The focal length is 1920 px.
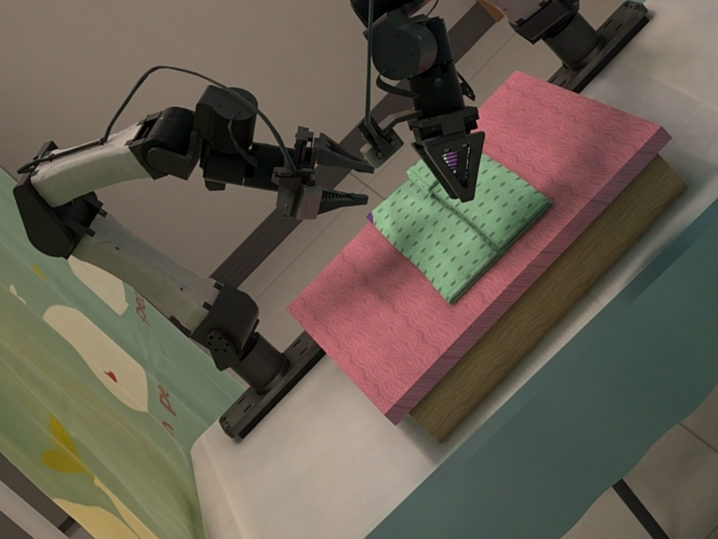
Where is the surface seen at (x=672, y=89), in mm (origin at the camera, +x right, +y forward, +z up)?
(396, 2432, 227)

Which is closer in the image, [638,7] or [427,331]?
[427,331]

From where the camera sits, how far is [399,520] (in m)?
2.183

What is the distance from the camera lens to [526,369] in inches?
86.01

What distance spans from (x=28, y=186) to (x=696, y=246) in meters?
0.872

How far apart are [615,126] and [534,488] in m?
0.432

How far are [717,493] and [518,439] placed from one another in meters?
1.015

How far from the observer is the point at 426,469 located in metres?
2.190

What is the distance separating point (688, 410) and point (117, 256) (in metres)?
0.799

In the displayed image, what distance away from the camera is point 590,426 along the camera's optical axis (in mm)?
2193

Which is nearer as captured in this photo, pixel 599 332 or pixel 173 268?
pixel 599 332

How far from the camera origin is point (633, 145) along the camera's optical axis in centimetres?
218.3

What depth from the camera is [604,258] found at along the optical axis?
220.7 centimetres

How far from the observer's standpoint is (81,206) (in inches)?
100.57

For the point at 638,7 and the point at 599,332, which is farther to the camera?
the point at 638,7

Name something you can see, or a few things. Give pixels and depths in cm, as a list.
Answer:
- board [556,257]: 216.8 cm

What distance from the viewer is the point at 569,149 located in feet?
7.560

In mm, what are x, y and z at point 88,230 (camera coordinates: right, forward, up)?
(-357, 2541, 51)
